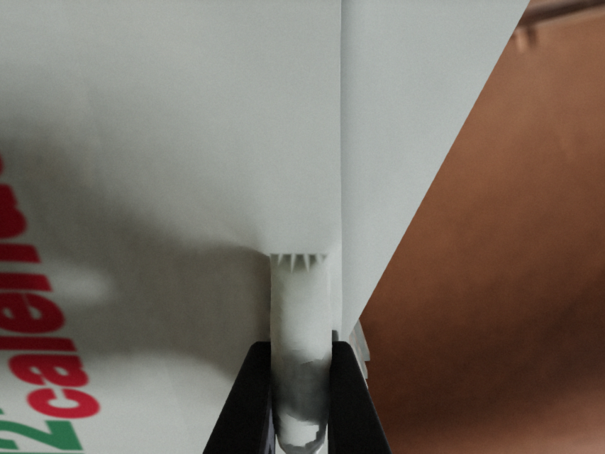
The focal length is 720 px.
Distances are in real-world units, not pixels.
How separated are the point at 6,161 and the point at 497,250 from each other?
0.463ft

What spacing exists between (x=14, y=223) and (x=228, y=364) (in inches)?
1.74

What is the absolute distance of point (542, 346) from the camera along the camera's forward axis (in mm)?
238

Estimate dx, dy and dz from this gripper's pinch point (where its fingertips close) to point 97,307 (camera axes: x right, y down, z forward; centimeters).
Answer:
(-3.8, -0.7, 1.6)

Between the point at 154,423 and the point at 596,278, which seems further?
the point at 596,278

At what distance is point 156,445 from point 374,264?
3.06 inches

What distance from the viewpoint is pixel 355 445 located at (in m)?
0.090

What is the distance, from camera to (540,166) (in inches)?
7.25

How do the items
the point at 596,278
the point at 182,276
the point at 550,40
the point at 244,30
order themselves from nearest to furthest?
the point at 244,30 < the point at 182,276 < the point at 550,40 < the point at 596,278

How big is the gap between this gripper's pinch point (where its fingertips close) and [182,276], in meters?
0.024

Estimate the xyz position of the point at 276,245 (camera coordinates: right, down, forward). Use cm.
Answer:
(-0.4, 0.3, 10.1)

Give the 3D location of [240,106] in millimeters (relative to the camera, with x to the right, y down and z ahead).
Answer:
(-8, -16, 95)

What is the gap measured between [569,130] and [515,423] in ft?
0.455

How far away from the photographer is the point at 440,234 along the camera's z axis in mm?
203

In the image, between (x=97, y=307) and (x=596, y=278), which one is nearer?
(x=97, y=307)

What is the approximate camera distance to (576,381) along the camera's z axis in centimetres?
25.1

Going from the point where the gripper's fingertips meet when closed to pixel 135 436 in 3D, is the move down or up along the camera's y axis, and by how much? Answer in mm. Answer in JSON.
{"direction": "down", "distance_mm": 26}

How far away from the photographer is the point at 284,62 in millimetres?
92

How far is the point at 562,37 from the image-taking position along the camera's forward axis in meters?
0.159

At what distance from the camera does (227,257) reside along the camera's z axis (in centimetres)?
10.9

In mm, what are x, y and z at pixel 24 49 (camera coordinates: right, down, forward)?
(-37, -24, 96)

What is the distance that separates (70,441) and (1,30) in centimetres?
10.9

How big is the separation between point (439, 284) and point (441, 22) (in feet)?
0.434

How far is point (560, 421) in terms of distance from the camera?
10.63 inches

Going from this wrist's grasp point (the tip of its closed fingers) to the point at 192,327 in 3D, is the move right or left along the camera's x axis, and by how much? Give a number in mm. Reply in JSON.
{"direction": "left", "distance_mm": 19}

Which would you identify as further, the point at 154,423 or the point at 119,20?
the point at 154,423

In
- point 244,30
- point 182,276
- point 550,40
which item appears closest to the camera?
point 244,30
